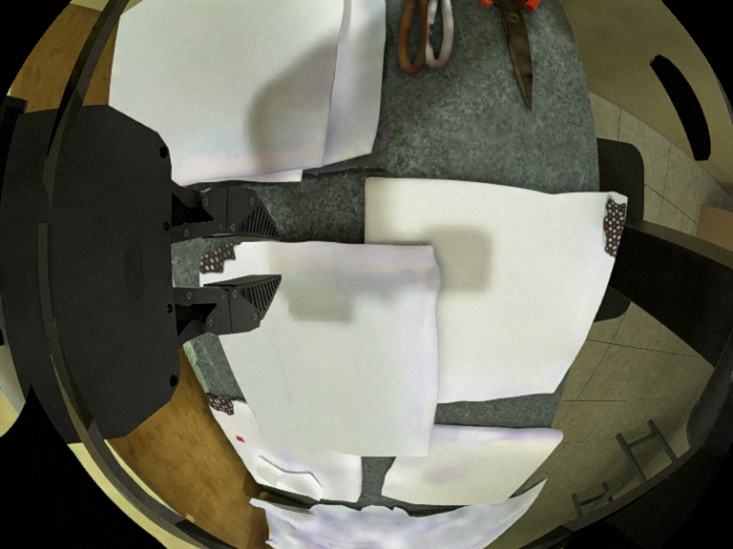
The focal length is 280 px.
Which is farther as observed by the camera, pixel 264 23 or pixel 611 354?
pixel 611 354

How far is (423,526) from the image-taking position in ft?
1.254

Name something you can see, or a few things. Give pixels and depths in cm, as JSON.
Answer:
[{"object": "red handled scissors", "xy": [516, 49], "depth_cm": 16.4}]

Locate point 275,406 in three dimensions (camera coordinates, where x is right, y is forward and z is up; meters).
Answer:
(-0.116, 0.312, -0.168)

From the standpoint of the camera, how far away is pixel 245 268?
0.873 feet

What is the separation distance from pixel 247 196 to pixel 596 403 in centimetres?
199.0

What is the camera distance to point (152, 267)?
6.1 cm

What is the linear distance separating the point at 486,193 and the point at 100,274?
0.784ft

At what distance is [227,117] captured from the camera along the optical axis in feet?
0.606

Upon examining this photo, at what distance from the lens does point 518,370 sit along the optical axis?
26.3 centimetres

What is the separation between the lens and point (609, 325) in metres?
0.995

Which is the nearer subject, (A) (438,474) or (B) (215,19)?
(B) (215,19)

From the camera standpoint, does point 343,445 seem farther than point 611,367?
No

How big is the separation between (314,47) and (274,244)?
180 mm

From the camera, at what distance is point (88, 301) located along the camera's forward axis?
38mm

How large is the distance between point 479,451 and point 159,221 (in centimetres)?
42.9

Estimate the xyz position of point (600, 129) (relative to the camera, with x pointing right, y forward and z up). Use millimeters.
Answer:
(949, 728, 589)

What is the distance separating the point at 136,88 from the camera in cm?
16.5
